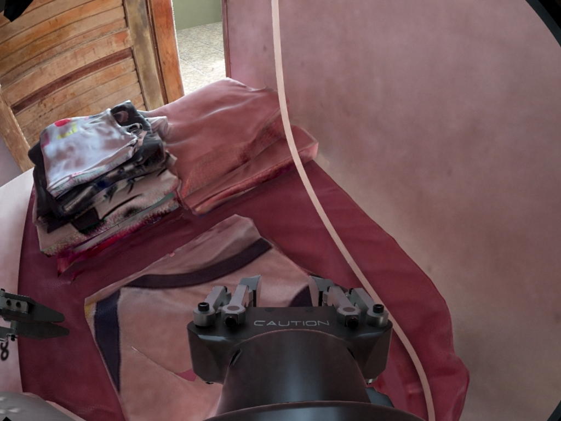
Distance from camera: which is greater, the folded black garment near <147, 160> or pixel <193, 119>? Pixel <193, 119>
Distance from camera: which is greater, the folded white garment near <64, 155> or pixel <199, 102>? Pixel <199, 102>
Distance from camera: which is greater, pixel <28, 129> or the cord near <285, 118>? Pixel <28, 129>
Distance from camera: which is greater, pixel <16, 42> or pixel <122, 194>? Pixel <16, 42>
